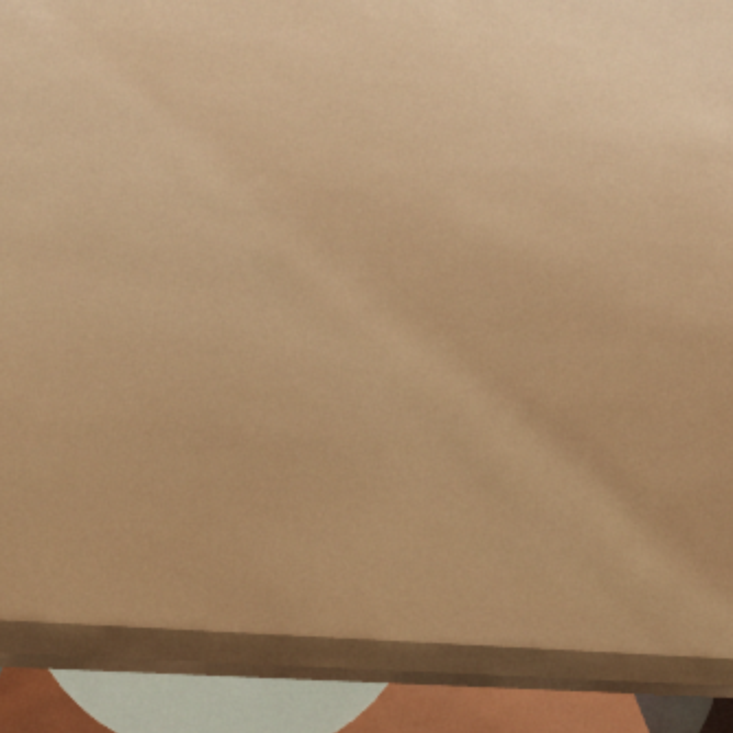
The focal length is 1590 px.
### Based on this wrist cam shot, is the point at [731, 9] left of where the TCP is now? (yes/no)
No

### up or down in the cam view to aim at the point at [731, 9]
Up

### How far is the point at [731, 9] beyond where the jaws currently end, along the gripper axis? I need it in centimetres.
1.1 centimetres

